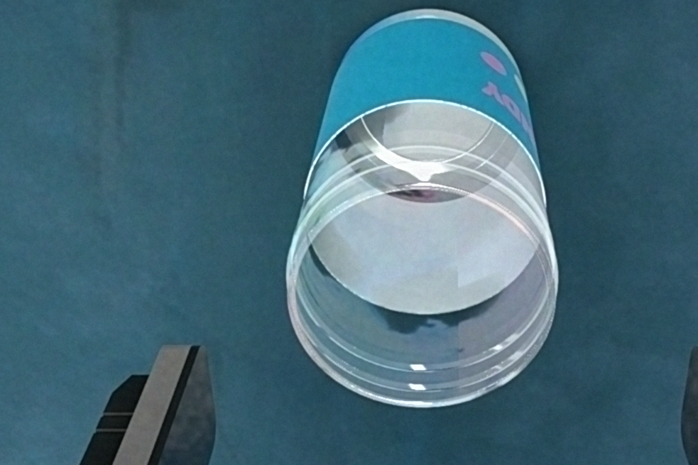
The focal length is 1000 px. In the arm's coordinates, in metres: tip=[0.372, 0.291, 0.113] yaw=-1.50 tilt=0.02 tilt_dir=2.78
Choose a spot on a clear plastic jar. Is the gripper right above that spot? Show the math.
Clear plastic jar: pixel (372, 245)
Going straight down, the gripper lands at: (446, 112)
Offset right in the picture ≈ -0.019 m
Offset up in the picture ≈ -0.018 m
Picture right, in the arm's axes = (cos(yaw), sin(yaw)) = (cos(-1.50), sin(-1.50)) = (0.071, -0.997)
Picture up, in the arm's axes = (-sin(yaw), cos(yaw)) = (0.997, 0.071)
Move = offset right × picture right + offset up × picture up = -0.019 × (0.071, -0.997) + (-0.018) × (0.997, 0.071) = (-0.019, 0.018) m
New position = tip + move = (0.372, 0.291) + (-0.019, 0.018) = (0.353, 0.309) m
Length of the move = √((-0.019)² + 0.018²) = 0.026 m
Lined up (within 0.02 m)? 0.026 ≥ 0.02, so no
